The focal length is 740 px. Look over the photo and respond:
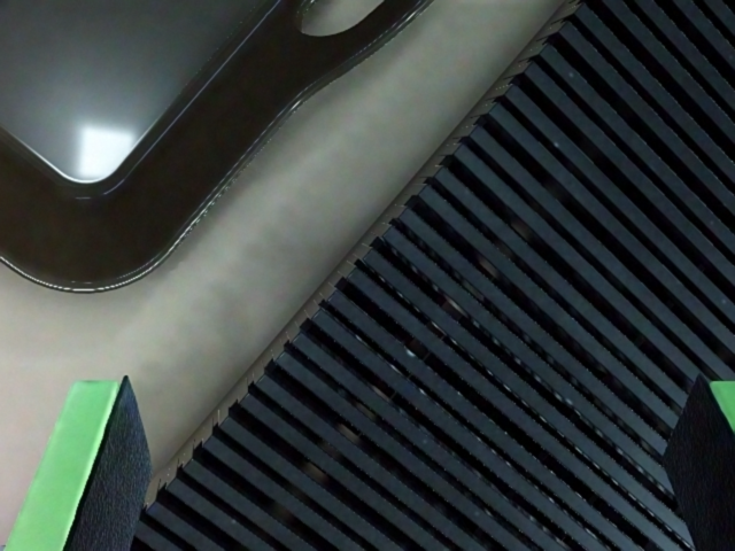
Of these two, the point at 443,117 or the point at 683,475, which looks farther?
the point at 443,117

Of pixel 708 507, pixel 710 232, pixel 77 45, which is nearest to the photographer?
pixel 708 507

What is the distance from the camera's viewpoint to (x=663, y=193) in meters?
0.234

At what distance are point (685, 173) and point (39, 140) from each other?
0.642 ft

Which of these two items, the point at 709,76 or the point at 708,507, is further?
the point at 709,76

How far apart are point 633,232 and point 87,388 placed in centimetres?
17.9

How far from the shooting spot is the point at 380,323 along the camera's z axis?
238 millimetres

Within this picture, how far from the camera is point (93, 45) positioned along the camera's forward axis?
0.212 metres

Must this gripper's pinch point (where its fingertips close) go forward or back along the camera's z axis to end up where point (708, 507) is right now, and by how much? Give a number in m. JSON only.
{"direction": "back", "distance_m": 0.020}

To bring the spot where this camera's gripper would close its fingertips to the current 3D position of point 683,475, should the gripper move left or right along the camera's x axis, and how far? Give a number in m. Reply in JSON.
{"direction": "right", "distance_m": 0.043}

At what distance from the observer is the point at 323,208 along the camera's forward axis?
23.4 cm

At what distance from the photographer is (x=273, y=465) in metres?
0.215

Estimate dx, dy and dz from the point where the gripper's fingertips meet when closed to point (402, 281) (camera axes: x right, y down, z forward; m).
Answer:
(0.003, -0.014, 0.088)

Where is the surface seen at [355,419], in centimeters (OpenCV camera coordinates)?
(-0.4, 4.3, 21.8)

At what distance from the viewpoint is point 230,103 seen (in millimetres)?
211

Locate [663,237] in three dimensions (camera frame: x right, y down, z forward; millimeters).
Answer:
(92, -12, 229)

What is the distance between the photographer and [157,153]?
21.6cm

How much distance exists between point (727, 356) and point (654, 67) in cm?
9.8

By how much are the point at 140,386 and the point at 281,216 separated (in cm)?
6.9

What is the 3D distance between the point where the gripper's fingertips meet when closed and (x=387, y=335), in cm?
8.9

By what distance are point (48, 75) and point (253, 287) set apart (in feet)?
0.279

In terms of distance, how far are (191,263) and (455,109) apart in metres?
0.097

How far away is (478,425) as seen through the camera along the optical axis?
8.86 inches

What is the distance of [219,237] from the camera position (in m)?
0.229

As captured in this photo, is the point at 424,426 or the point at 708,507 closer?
the point at 708,507

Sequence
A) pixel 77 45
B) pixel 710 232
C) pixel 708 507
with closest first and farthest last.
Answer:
pixel 708 507 < pixel 77 45 < pixel 710 232

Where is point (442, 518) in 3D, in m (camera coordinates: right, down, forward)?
(0.023, 0.075, 0.227)
